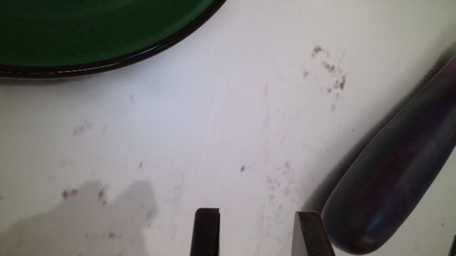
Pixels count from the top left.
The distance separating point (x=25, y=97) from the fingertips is 127 mm.
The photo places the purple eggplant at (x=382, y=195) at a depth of 218 mm.
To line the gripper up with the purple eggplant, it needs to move 80 mm to the right.
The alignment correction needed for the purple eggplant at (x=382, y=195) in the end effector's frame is 80 mm to the right and 47 mm down.
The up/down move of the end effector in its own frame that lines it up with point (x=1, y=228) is 34 mm down.
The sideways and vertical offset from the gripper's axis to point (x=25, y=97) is 103 mm to the left and 20 mm up.
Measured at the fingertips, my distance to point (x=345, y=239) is 114 mm.
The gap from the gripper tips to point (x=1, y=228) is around 126 mm.
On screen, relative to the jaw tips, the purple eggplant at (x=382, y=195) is higher.
